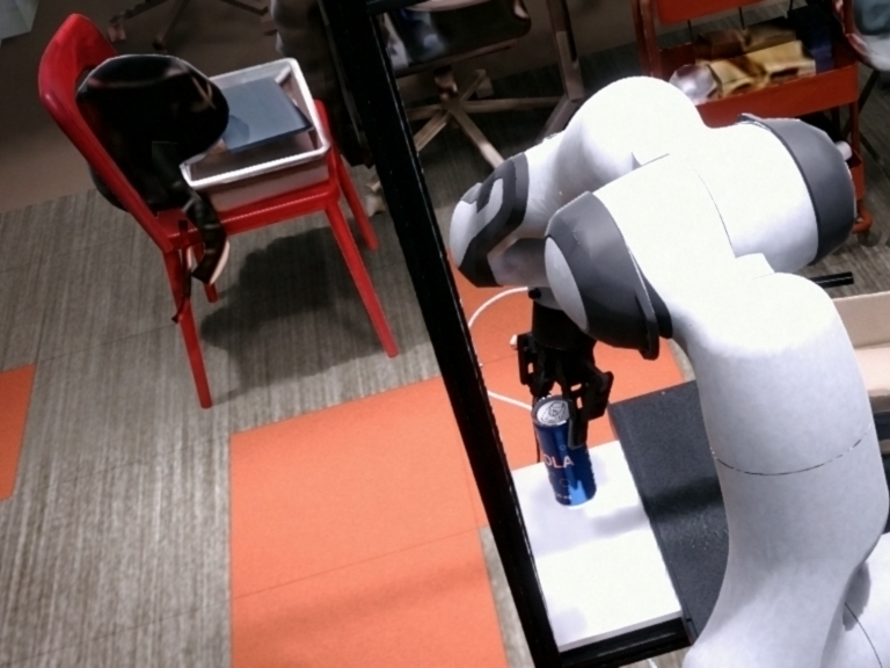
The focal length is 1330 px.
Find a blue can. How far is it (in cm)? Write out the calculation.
Location: (581, 483)
Endpoints: (549, 395), (581, 507)
Size in pixels = sqrt((581 - 549)^2 + (507 - 395)^2) = 116 px
Real size ≈ 13.9 cm
Distance = focal length * real size / size in pixels = 1330 * 13.9 / 116 = 159.4 cm
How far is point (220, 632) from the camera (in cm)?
253.5
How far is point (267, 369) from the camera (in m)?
3.159
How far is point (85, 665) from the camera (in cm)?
253.4
